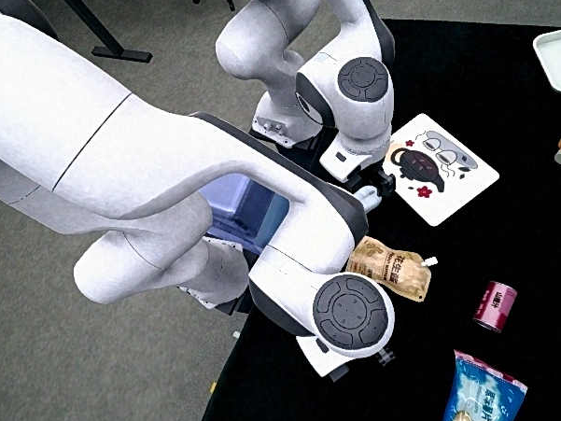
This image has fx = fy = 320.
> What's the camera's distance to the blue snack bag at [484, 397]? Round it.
Somewhere near 60 centimetres.
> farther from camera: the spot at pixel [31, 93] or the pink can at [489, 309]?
It would be the pink can at [489, 309].
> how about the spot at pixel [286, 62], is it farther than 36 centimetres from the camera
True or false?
true
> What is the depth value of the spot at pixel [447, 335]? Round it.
That's 68 centimetres.
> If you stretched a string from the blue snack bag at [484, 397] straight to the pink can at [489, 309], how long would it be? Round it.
They're about 16 centimetres apart.
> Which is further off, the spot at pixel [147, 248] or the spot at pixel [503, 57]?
The farther one is the spot at pixel [503, 57].
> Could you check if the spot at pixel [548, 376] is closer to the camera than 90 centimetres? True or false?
true
